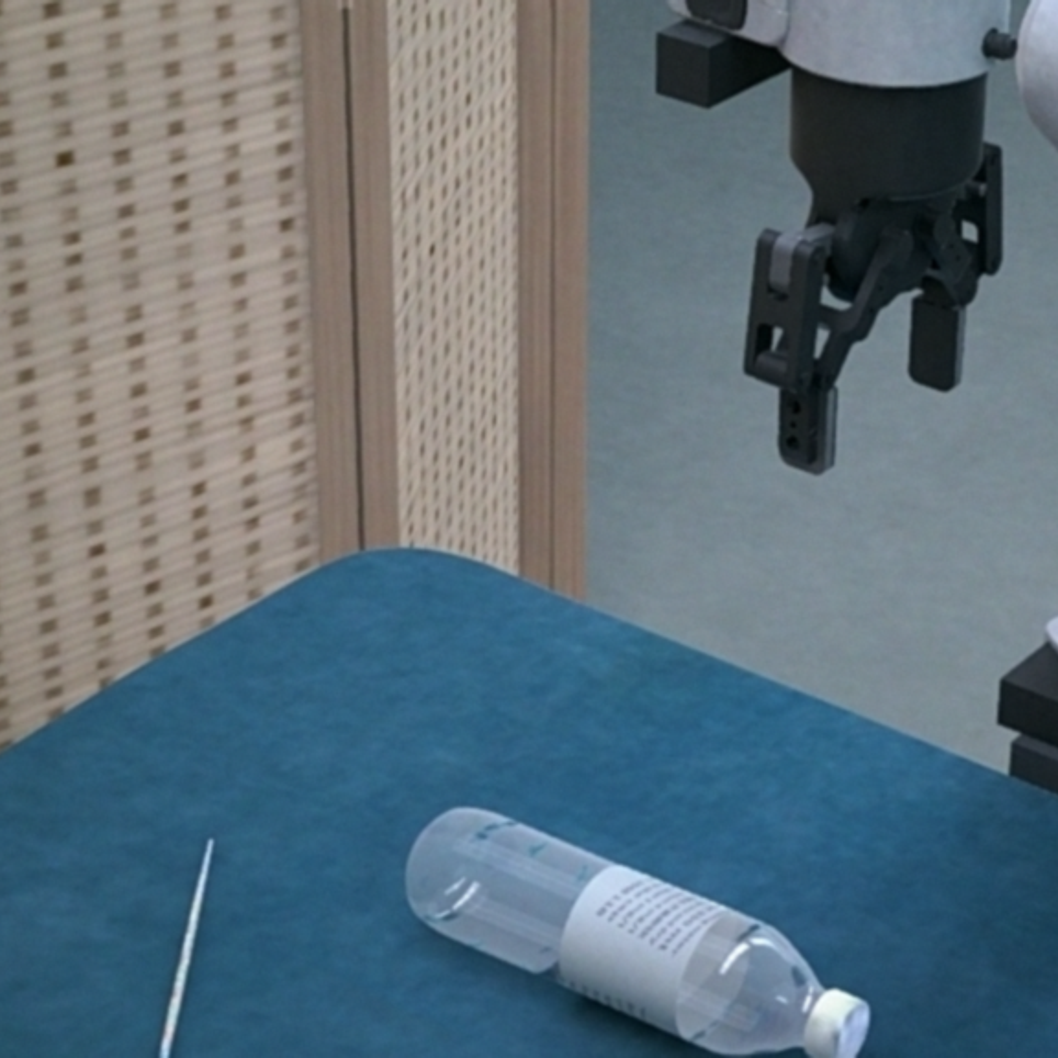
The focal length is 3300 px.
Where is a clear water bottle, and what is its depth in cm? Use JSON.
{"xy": [553, 915], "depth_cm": 147.9}
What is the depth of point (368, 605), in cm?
180.4
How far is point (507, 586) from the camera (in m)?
1.83
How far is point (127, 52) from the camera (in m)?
2.09
